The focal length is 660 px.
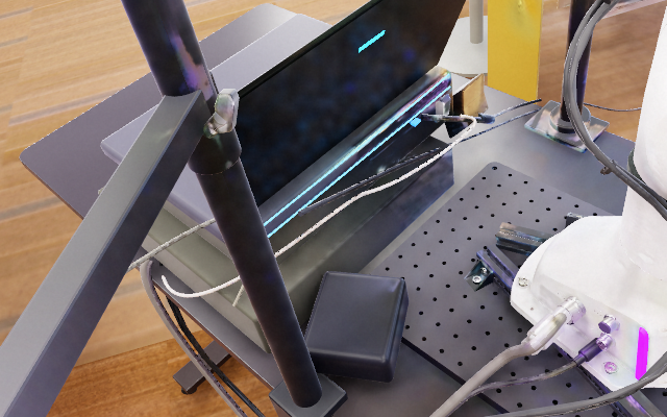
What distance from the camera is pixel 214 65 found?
126.7 cm

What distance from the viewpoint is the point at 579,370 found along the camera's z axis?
26.97 inches

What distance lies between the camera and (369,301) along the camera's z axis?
73.9cm

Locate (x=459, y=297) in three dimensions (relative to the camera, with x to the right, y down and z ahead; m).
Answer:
(0.150, 0.106, 0.782)

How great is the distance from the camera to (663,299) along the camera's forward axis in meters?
0.58

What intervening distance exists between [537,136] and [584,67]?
0.13 m

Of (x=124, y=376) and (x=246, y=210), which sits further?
(x=124, y=376)

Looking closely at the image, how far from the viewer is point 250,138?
58.0cm

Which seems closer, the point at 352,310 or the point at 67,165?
the point at 352,310

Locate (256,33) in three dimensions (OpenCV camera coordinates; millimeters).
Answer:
(-155, -352, 1323)

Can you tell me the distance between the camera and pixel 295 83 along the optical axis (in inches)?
22.45

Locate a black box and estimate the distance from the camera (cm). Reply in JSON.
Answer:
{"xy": [345, 308], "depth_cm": 74.0}

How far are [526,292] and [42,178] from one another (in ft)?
2.66

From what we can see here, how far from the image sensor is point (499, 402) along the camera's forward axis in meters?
0.68

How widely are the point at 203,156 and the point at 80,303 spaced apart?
0.530ft

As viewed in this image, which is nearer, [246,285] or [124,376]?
[246,285]

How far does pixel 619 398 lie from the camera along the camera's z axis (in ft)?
1.74

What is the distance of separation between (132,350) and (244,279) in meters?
1.35
